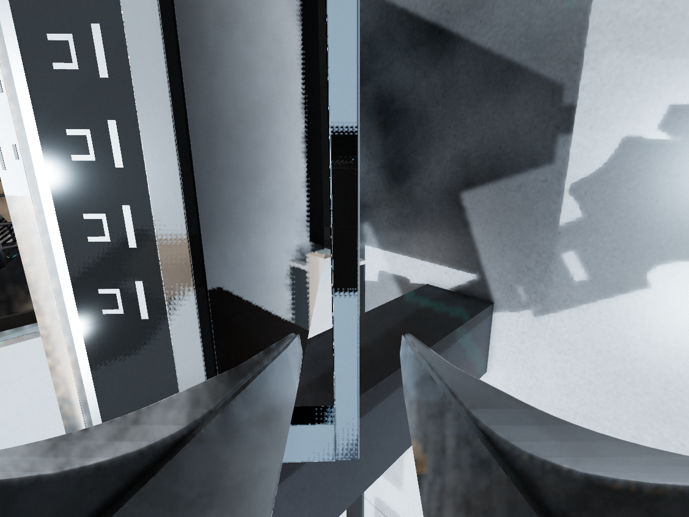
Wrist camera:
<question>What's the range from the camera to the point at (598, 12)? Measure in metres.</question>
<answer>0.436 m</answer>
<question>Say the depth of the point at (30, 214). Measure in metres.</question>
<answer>0.136 m</answer>
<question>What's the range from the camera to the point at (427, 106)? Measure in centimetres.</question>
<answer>64.0 cm</answer>
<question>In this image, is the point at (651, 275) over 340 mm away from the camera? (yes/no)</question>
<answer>yes</answer>
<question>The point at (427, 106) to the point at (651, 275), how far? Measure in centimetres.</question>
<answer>43.6 cm</answer>
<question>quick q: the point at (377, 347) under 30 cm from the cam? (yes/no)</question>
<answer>no</answer>
